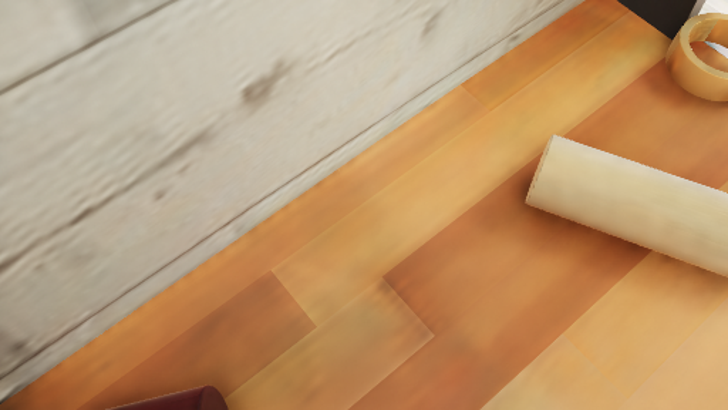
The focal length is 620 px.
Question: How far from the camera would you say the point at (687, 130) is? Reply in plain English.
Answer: About 27.6 cm from the camera.

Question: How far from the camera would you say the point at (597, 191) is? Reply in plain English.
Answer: About 23.0 cm from the camera.

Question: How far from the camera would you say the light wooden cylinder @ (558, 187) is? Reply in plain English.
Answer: About 23.3 cm from the camera.

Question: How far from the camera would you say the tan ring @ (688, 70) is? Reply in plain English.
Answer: About 27.9 cm from the camera.

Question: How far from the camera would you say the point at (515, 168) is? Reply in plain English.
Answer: About 26.6 cm from the camera.

